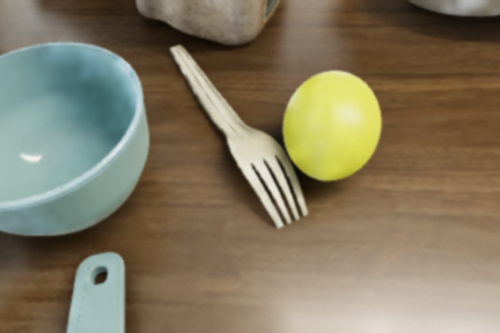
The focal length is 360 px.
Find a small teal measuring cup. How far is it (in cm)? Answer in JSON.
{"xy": [85, 308], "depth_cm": 14.2}
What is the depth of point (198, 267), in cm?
16.3
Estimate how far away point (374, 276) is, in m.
0.157
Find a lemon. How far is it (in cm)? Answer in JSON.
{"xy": [350, 127], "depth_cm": 15.5}
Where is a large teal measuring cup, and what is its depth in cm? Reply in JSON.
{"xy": [85, 108], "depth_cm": 19.8}
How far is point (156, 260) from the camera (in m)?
0.165
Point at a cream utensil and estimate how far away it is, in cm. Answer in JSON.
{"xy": [249, 150], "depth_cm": 18.1}
